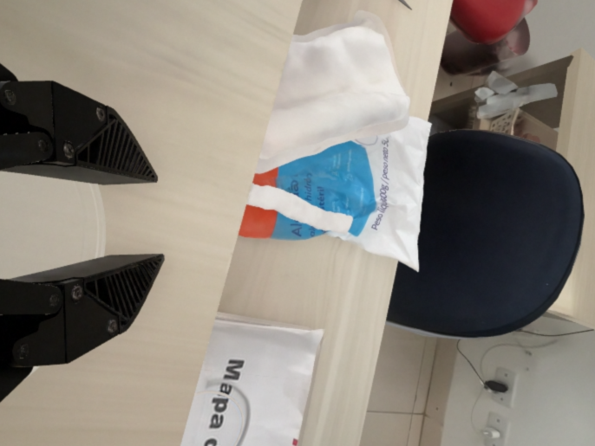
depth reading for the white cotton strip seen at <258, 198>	47.4 cm
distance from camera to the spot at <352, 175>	56.6 cm
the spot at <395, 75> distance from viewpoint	56.8 cm
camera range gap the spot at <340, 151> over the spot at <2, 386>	45.6 cm
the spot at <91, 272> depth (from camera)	14.1 cm
